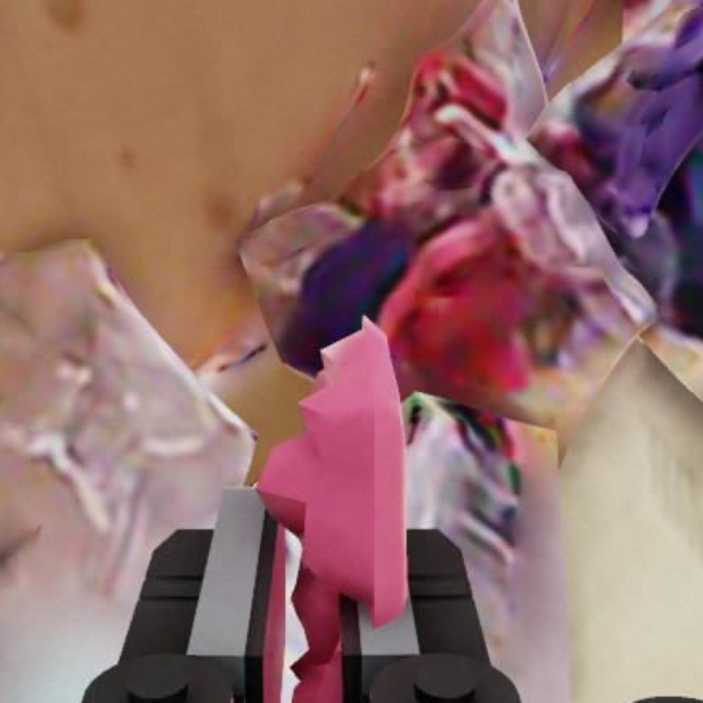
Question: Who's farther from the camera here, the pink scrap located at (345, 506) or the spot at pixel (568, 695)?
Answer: The spot at pixel (568, 695).

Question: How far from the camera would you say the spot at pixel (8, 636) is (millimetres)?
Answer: ~318 mm.

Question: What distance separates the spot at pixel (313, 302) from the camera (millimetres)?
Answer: ~427 mm.

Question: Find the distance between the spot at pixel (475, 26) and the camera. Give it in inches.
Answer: ~17 in.

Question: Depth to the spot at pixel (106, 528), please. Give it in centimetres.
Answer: ~36 cm.

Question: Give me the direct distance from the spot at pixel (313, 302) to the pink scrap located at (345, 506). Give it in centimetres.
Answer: ~32 cm.

